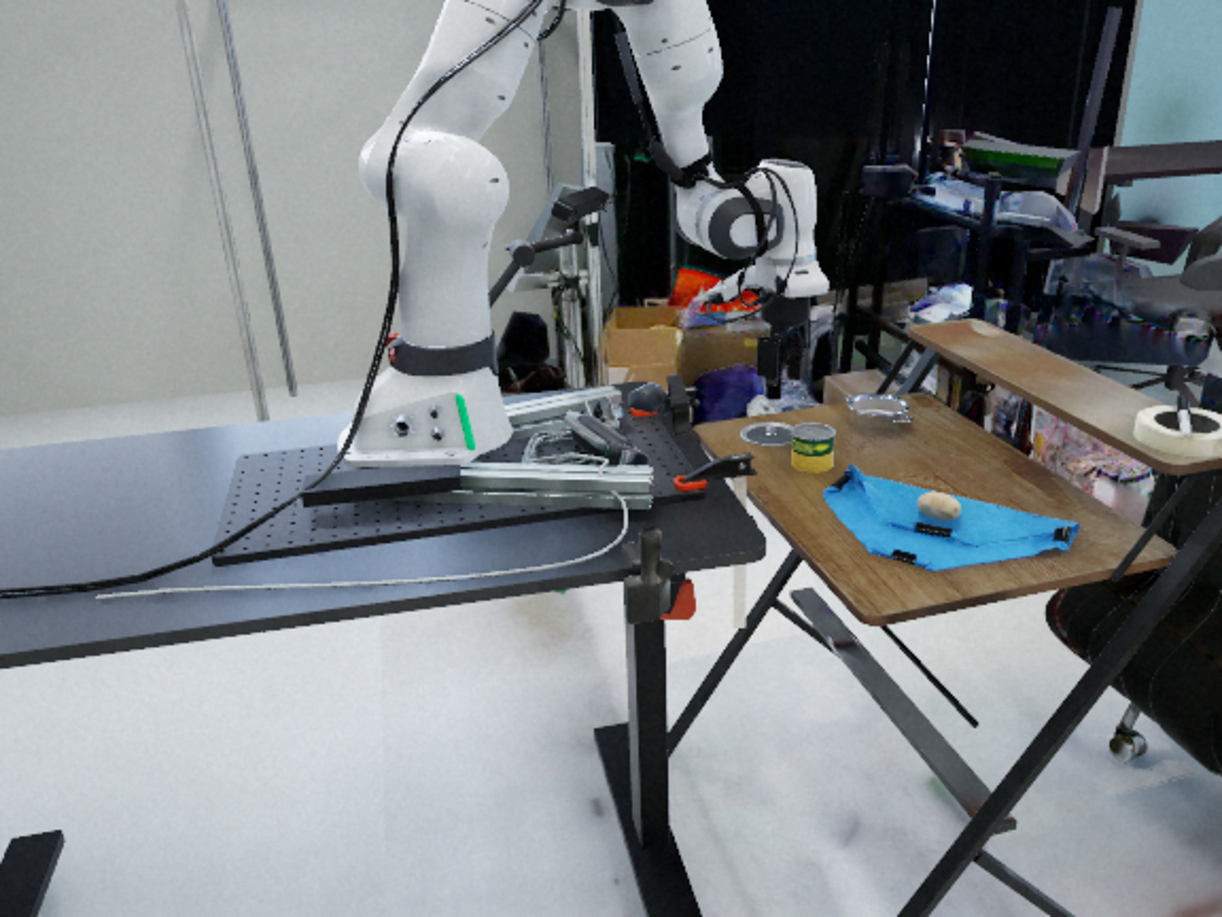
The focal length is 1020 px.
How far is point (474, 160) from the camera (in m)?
1.109
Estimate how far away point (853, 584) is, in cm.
123.0
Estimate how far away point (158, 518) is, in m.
1.284
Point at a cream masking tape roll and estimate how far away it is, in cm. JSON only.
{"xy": [1161, 425], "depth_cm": 126.9}
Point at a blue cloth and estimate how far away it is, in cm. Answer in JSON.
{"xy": [881, 516], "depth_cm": 137.0}
